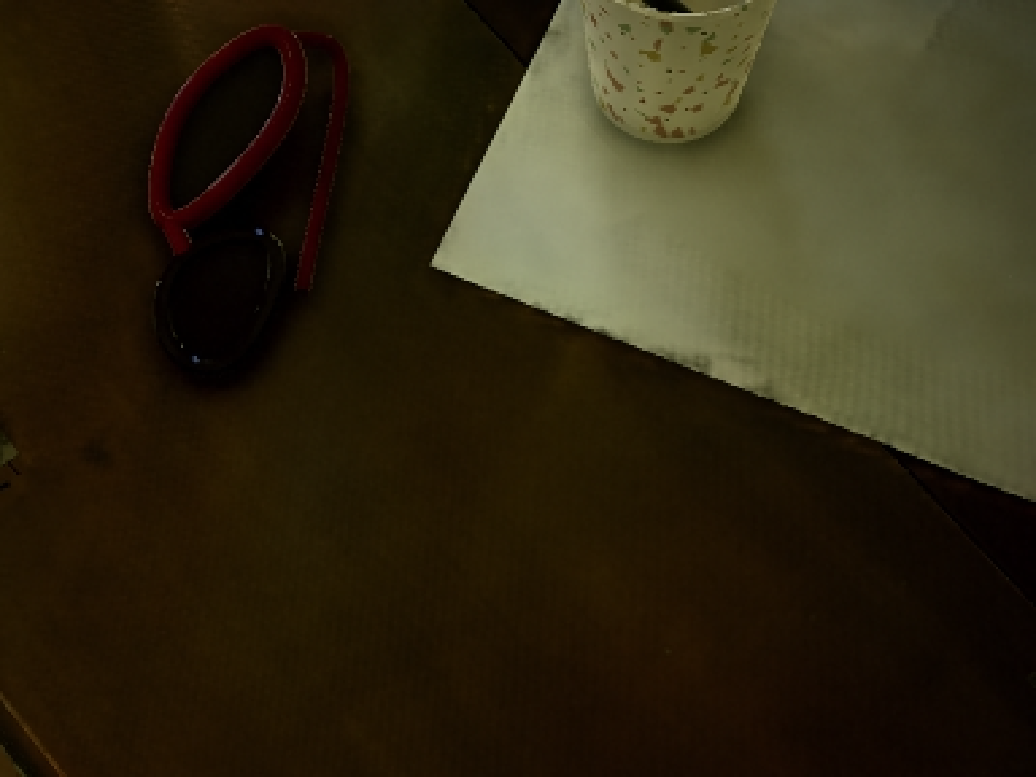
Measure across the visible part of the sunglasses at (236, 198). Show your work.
Physical size ≈ 14.2 cm
Edges: (201, 374), (271, 24)
Size in pixels = √((271 - 201)² + (374 - 24)²) = 357 px
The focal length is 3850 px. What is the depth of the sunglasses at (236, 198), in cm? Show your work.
Distance = focal length · physical size / size in pixels = 3850 · 14.2 / 357 = 153.1 cm
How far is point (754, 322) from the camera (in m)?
1.45
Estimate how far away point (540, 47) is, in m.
1.51
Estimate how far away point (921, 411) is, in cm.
143.1
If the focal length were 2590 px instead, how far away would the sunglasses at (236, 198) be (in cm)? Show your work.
Distance = focal length · physical size / size in pixels = 2590 · 14.2 / 357 = 103.0 cm
